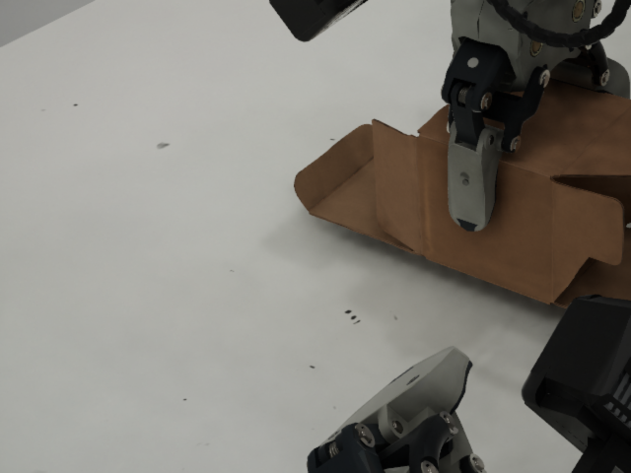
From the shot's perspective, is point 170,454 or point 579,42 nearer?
point 579,42

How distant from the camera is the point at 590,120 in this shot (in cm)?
76.5

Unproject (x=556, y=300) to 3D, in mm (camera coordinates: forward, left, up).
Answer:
(776, -120, -32)

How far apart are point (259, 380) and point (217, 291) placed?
3.06 inches

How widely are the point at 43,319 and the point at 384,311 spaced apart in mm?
180

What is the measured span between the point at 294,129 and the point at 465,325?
21.5cm

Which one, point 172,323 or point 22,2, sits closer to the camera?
point 172,323

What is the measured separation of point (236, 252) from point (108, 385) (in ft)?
0.392

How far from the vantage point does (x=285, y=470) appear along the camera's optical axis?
0.723m

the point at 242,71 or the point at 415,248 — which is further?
the point at 242,71

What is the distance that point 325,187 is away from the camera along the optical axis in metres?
0.867

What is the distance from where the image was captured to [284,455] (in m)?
0.731

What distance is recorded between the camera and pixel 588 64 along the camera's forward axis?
77.0cm

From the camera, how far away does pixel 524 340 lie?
78.3 cm

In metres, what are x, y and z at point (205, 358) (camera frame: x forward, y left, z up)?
(0.792, 0.056, -0.062)

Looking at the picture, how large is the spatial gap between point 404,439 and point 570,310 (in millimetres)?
91

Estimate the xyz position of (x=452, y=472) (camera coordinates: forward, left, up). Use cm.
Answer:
(53.1, -4.6, -8.0)

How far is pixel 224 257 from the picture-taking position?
85.9cm

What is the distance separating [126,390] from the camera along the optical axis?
777mm

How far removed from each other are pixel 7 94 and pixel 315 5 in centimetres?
33.2

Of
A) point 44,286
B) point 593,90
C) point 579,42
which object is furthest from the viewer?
point 44,286

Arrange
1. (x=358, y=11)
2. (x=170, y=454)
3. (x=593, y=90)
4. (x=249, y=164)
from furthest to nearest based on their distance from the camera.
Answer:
(x=358, y=11) → (x=249, y=164) → (x=593, y=90) → (x=170, y=454)

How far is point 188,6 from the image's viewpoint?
109.7 cm
